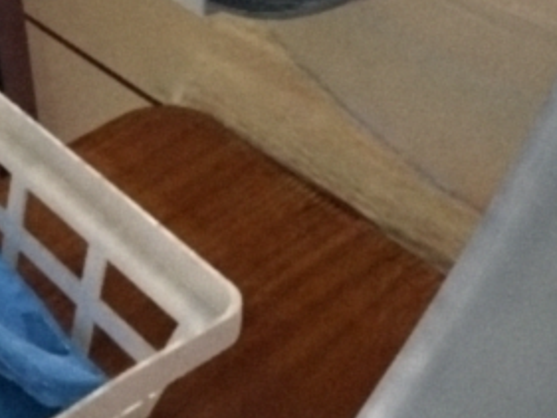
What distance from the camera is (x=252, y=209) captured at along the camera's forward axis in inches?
12.70

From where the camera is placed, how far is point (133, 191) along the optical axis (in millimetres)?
326

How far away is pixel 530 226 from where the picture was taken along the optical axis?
0.123m

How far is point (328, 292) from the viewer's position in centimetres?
30.0

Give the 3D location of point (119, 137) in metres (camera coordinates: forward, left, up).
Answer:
(0.344, 0.053, 0.024)

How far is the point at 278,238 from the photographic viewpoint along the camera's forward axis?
0.314 metres

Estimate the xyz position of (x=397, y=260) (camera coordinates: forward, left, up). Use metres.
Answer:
(0.310, -0.033, -0.015)

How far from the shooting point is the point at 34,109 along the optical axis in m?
0.434

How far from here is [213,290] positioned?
21.8cm

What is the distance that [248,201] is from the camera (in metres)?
0.325

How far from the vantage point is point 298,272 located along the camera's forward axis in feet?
0.999
